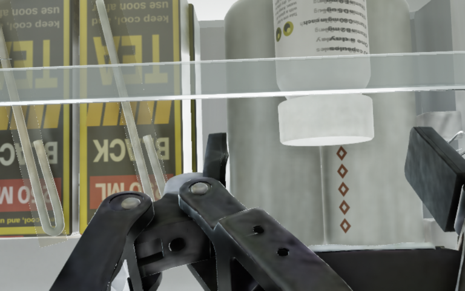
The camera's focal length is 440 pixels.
**Question:** What lateral offset separates the surface at (83,145) from the gripper's fingertips? (Unit: centimeters) Round it.
**Answer:** Looks like 11 centimetres left.

**Question:** Given the gripper's current pointing direction, how far ahead of the fingertips is the surface at (83,145)? (Unit: centimeters) Round it.
**Answer:** 4 centimetres more.

**Question:** How far to the left or right of where the gripper is pointing is the surface at (355,176)? (Unit: centimeters) Round it.
**Answer:** Around 4 centimetres right.

**Question:** Need the vertical delta between the gripper's pointing axis and the surface at (355,176) in end-effector coordinates. (Unit: centimeters) Round it.
**Answer:** Looks like 4 centimetres down.

**Question:** What forward distance along the tool axis separates the fingertips from the surface at (355,176)? (Unit: centimeters) Round it.
**Answer:** Looks like 5 centimetres.

